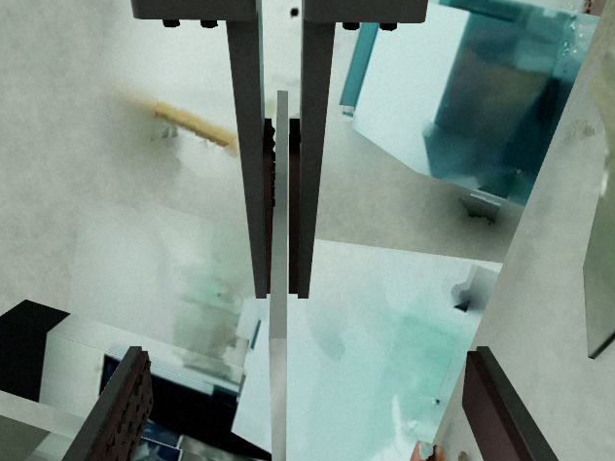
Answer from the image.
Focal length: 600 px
Between the spot at pixel [496, 372] and the thin grey rectangular plate at pixel [280, 337], the distance is 66 millimeters.
The thin grey rectangular plate at pixel [280, 337] lies at roughly 138 millimeters from the camera.
Given the spot at pixel [506, 379] and the spot at pixel [331, 34], the farther one from the lens is the spot at pixel [506, 379].
The estimated depth of the spot at pixel [496, 372] from the camera is 165 millimeters.
